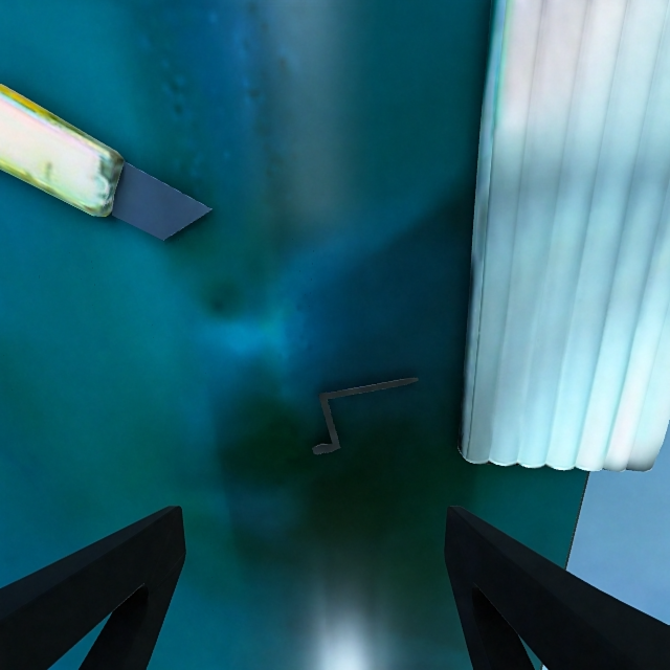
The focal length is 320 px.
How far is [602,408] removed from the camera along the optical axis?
12.6 cm

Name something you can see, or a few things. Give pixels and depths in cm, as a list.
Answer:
- bent metal strip (331,426): 14.4 cm
- yellow utility knife (63,150): 10.4 cm

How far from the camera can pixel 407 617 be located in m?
0.186

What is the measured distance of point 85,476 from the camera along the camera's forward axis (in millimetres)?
155

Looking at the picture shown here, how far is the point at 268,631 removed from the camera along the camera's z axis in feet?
0.624

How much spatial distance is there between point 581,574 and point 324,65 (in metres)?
1.705

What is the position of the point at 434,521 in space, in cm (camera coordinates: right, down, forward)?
(5.1, 9.5, 16.4)

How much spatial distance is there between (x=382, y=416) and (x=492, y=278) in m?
0.073

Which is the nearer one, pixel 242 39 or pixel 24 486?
pixel 242 39

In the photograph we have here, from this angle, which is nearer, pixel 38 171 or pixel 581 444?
pixel 38 171

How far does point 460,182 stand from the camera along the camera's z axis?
115mm

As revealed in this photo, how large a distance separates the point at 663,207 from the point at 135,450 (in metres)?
0.226

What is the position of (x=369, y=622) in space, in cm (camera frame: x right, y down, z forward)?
(2.0, 16.7, 18.8)

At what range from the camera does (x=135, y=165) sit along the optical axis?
0.113 metres

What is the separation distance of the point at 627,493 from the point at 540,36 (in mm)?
1463

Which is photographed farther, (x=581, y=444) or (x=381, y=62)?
(x=581, y=444)

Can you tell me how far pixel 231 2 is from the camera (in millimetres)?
99

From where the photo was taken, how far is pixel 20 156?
0.104 metres
